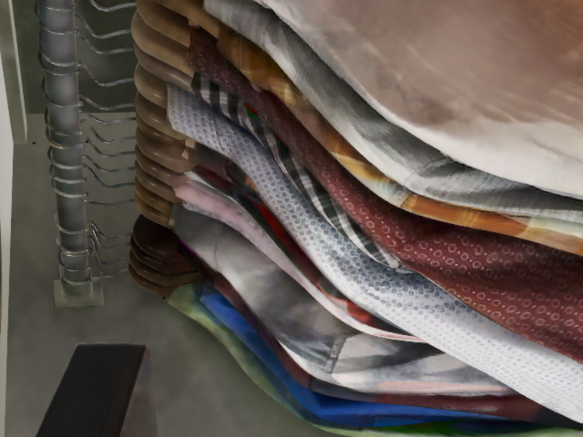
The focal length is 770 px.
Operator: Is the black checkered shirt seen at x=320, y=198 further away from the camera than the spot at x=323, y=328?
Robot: no
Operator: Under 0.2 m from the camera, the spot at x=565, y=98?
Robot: no
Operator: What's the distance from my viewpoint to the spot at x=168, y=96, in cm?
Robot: 59 cm
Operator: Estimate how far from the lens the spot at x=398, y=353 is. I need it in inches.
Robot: 24 in
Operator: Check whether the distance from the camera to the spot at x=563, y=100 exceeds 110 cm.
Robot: no
